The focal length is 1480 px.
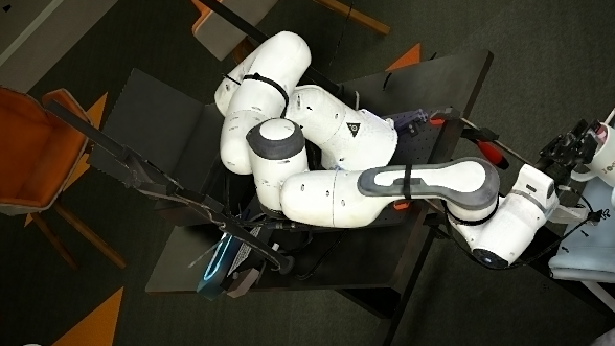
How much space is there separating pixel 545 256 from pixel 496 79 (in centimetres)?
145.1

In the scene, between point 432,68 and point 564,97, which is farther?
point 564,97

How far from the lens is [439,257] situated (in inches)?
176.06

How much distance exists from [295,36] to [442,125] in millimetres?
390

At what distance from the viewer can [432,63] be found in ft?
11.33

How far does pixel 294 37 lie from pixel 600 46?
5.112 ft

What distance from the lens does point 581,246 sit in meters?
2.88

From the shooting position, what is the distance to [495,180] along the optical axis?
271.0 centimetres

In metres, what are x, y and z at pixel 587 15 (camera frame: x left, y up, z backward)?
(-0.860, 0.486, -4.545)

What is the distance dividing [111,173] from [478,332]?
3.633 feet

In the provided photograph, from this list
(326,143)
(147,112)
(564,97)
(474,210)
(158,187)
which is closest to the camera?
(474,210)

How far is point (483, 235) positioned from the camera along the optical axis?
2747 millimetres

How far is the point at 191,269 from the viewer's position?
3.92 metres

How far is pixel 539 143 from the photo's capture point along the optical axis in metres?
4.38

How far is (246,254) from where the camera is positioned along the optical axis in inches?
142.15

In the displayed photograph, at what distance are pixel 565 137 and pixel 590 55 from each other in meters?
1.60

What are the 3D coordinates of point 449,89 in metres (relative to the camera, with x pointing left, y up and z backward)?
(-0.319, 0.188, -3.324)

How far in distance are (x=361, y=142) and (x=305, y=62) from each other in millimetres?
243

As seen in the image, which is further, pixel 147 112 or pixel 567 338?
pixel 147 112

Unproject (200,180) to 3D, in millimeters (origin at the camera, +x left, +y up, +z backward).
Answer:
(283, -19, -3892)

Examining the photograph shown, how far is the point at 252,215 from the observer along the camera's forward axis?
3685 mm

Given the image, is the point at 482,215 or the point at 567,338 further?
the point at 567,338

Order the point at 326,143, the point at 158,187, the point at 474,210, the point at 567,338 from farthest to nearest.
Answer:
the point at 567,338 > the point at 326,143 > the point at 158,187 > the point at 474,210
